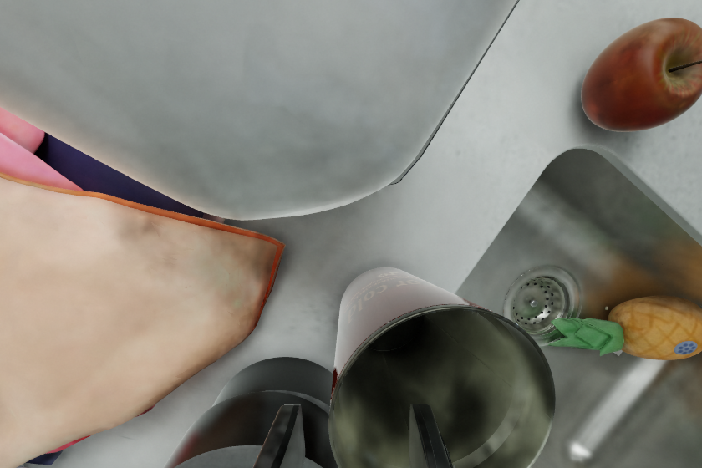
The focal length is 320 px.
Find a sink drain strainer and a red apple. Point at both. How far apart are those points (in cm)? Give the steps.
Sink drain strainer: pixel (532, 304), depth ≈ 46.3 cm
Red apple: pixel (662, 63), depth ≈ 19.5 cm
Offset in the image plane ≈ 17.7 cm
Depth offset = 46.3 − 19.5 = 26.8 cm
Straight-line distance = √(offset in the image plane² + depth offset²) = √(17.7² + 26.8²) = 32.1 cm
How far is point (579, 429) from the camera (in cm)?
48.6
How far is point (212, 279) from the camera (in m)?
0.214
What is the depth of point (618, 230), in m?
0.373
